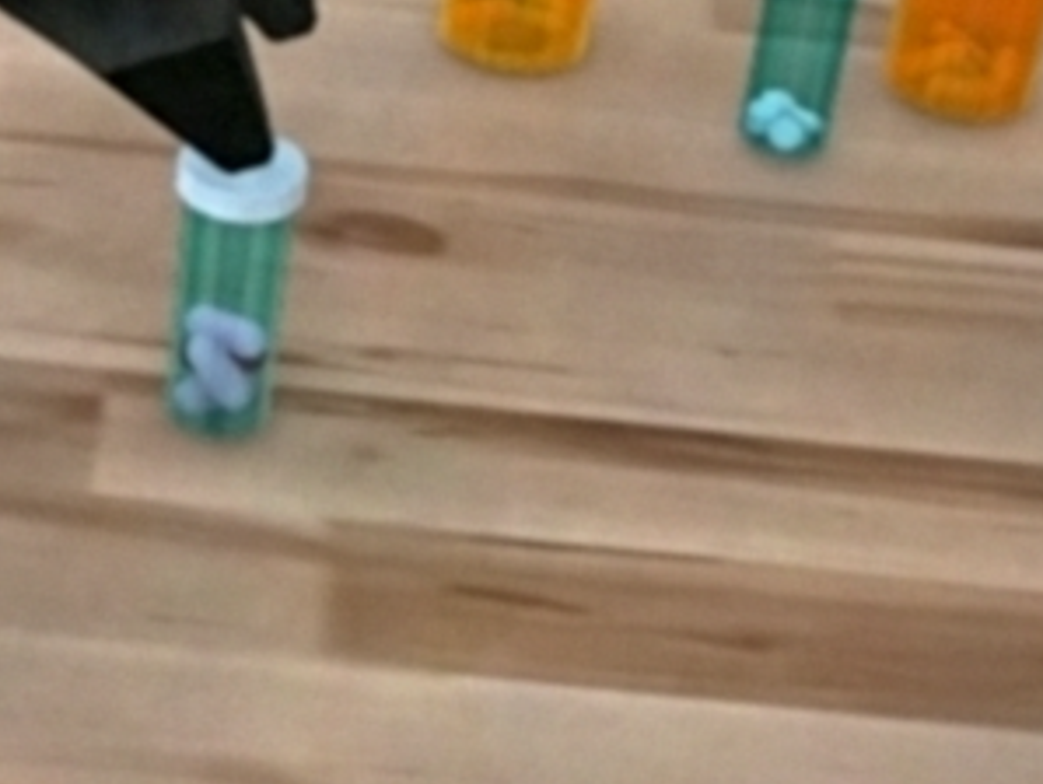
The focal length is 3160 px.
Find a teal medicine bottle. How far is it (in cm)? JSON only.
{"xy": [218, 267], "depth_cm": 63.8}
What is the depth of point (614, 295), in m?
0.725
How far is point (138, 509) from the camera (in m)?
0.637
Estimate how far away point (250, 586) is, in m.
0.620
